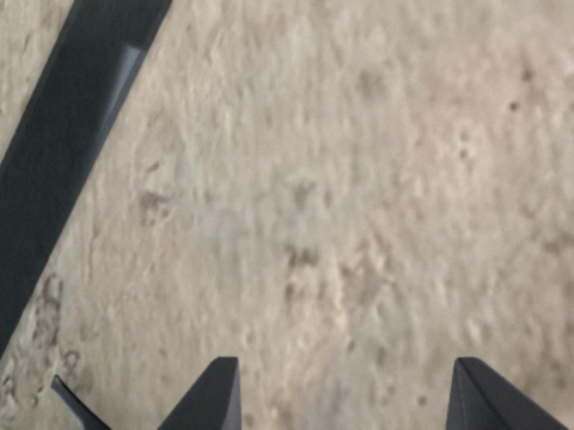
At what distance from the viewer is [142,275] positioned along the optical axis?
0.31m

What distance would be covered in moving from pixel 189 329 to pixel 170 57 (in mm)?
117

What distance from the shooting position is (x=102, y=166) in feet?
1.13

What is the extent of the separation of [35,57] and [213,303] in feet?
0.63

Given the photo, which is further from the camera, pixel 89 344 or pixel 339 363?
pixel 89 344

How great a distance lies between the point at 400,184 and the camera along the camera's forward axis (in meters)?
0.24

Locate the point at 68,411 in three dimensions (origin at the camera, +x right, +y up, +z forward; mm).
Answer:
(-92, -83, 326)

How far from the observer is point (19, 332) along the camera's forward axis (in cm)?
36.1

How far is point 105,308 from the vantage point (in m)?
0.32

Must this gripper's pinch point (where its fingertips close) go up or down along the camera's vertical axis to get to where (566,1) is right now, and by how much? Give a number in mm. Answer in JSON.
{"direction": "up", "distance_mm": 83}

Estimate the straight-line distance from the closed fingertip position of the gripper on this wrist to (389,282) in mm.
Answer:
139

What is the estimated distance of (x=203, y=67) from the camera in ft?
1.02

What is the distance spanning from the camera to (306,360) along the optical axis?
0.25m

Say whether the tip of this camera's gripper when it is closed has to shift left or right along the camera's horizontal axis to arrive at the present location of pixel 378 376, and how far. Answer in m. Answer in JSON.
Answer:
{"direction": "right", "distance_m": 0.020}

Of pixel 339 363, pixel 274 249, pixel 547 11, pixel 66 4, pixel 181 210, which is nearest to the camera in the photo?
pixel 547 11

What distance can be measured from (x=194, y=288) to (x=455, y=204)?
0.363 feet

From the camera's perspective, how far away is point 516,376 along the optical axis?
0.20 meters

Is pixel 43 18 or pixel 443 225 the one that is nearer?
pixel 443 225

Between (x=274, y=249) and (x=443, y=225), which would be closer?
(x=443, y=225)

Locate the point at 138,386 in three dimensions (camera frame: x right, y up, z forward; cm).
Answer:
(-5.8, -6.7, 30.1)

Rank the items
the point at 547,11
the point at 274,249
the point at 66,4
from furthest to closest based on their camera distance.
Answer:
1. the point at 66,4
2. the point at 274,249
3. the point at 547,11

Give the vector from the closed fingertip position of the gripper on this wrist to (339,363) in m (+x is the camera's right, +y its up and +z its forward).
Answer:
(0.009, -0.024, 0.143)

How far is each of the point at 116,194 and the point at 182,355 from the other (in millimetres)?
84

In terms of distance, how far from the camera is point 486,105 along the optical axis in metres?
0.23

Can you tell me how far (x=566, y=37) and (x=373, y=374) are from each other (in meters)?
0.11

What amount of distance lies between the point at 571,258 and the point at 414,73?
7.9 centimetres

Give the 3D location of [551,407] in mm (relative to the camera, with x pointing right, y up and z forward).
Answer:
(68, -50, 198)
